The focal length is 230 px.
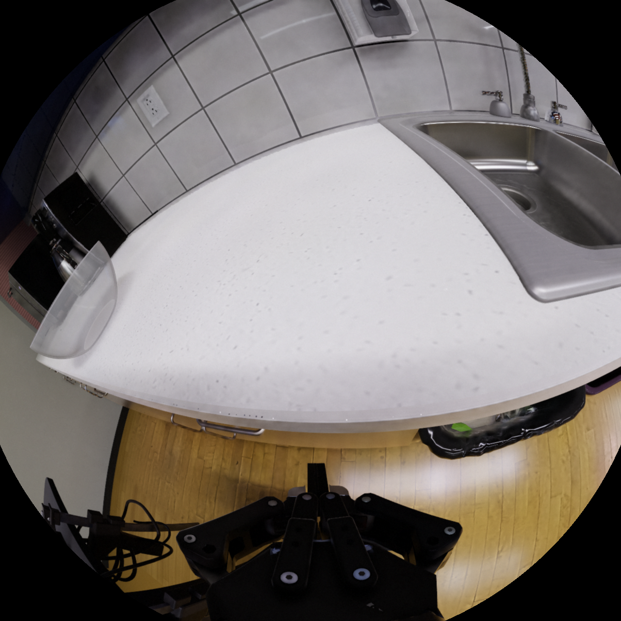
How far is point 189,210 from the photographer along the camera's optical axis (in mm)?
405

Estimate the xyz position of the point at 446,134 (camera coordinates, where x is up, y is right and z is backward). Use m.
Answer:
(0.367, 0.283, -0.328)

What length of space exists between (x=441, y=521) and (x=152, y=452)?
5.483 feet

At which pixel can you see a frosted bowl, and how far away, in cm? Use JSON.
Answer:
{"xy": [79, 296], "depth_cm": 18.1}

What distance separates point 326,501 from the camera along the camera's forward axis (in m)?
0.092

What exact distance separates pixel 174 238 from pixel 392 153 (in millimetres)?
342

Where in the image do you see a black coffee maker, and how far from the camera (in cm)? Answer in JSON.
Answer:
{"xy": [71, 207], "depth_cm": 42.7}

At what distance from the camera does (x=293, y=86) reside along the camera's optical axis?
37.0 centimetres

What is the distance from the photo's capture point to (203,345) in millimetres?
141

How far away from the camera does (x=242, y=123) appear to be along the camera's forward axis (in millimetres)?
452

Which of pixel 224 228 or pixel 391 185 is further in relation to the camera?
pixel 224 228

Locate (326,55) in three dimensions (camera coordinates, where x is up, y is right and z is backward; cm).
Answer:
(57.9, 3.6, -29.7)

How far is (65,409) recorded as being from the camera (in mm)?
840

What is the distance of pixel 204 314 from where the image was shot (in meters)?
0.161

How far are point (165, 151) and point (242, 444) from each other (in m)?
1.213

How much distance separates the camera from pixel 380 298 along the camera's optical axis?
0.377ft

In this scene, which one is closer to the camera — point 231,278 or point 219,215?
point 231,278

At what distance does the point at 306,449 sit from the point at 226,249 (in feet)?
2.973

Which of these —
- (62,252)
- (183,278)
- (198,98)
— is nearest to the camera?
(183,278)
